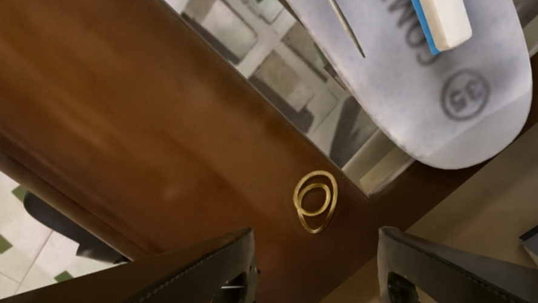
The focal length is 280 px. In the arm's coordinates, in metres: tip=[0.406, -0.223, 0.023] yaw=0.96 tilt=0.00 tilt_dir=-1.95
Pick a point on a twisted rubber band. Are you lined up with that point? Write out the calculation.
Twisted rubber band: at (297, 203)
Where the gripper would land: (314, 197)
Gap right in the image: about -0.007 m
Gap up in the image: about -0.002 m
Image right, in the arm's axes = (cos(yaw), sin(yaw)) = (cos(0.96), sin(0.96)) = (0.574, 0.819)
Image up, in the arm's axes = (-sin(yaw), cos(yaw)) = (-0.819, 0.574)
Move = gap right * image right + gap up * image up = -0.007 * (0.574, 0.819) + (-0.002) * (-0.819, 0.574) = (-0.002, -0.007) m
Goal = tip + move = (0.406, -0.223) + (-0.002, -0.007) = (0.404, -0.230) m
Length of the move = sqrt((-0.002)^2 + (-0.007)^2) = 0.007 m
Lined up (within 0.02 m)? 0.007 < 0.02, so yes
